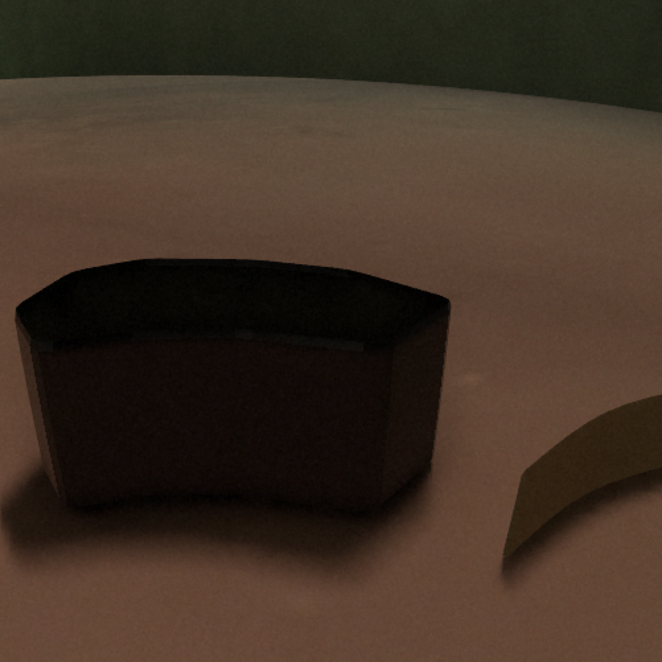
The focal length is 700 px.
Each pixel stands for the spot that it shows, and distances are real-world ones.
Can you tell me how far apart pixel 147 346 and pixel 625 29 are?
0.849 metres

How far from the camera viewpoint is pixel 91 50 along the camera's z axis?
1.014 meters

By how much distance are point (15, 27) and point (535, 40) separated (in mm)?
854

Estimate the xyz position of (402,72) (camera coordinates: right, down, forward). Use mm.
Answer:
(97, -335, 868)

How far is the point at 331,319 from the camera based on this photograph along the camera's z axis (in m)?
0.101

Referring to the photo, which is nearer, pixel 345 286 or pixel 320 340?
pixel 320 340

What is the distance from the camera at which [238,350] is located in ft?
0.261

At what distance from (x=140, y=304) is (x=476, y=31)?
0.829 m

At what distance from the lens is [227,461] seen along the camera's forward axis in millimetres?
87

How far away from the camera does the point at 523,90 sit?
823 mm

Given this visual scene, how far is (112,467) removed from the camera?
0.084 meters

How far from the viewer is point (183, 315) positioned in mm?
103

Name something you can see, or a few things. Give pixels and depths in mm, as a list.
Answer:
- dark brown ring (132, 362): 79 mm

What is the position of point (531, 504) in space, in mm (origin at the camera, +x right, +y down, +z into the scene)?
(24, 21, 80)

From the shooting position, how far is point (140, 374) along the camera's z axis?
80 mm
